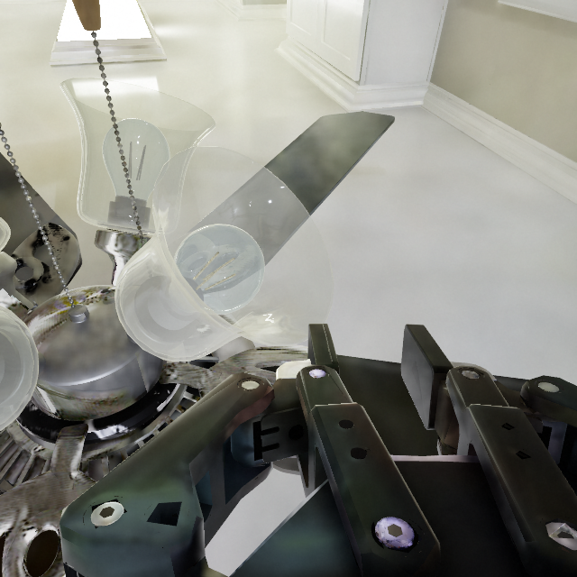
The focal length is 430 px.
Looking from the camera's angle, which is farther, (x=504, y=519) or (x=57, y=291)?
(x=57, y=291)

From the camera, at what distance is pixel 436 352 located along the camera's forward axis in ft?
0.45

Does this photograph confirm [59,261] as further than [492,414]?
Yes

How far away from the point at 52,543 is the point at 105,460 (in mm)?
71

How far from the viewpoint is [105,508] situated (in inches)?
2.89

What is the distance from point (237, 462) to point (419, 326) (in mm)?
81

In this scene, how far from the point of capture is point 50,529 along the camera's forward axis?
27.2cm

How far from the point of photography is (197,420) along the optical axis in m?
0.10

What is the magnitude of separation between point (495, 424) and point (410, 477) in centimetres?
2.2

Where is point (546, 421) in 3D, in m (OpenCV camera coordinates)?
(0.065, 0.034, 0.110)

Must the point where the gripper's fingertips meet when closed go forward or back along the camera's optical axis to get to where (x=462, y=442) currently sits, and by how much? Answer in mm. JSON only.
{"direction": "back", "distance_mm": 65}

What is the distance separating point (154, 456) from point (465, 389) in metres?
0.08

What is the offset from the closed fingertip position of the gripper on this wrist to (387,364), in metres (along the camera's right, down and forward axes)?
(0.062, 0.048, 0.233)

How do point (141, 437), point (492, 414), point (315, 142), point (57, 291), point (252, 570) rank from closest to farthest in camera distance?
point (252, 570) → point (492, 414) → point (141, 437) → point (57, 291) → point (315, 142)

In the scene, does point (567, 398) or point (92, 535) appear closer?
point (92, 535)

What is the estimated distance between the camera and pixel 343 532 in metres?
0.07

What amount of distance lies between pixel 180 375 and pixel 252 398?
0.27m

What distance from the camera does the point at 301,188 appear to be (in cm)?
59.1

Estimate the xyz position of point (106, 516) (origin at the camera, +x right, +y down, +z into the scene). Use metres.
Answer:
(-0.030, 0.038, 0.072)

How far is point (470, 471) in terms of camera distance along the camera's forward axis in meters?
0.09

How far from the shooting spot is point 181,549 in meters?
0.07

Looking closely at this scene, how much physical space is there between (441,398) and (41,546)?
0.27m

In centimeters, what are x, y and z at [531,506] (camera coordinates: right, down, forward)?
(3.9, 3.5, 6.9)

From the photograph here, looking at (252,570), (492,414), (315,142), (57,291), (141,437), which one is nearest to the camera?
(252,570)

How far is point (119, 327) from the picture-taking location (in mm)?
337

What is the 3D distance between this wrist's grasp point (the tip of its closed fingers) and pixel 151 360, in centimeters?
23.8

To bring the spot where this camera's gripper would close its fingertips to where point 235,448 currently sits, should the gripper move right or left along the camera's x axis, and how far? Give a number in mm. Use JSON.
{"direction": "left", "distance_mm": 43}
